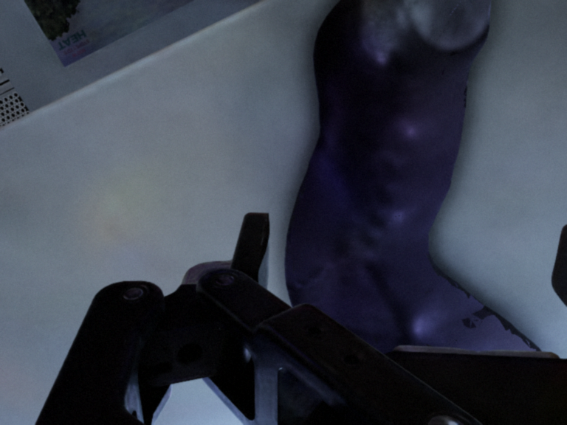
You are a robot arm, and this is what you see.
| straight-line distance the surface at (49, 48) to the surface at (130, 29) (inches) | 2.7 |
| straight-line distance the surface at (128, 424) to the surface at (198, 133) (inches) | 7.7 |
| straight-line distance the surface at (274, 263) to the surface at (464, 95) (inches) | 5.1 |
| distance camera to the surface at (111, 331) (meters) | 0.096 |
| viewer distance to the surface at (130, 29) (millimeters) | 401 |
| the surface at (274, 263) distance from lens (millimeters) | 287 |
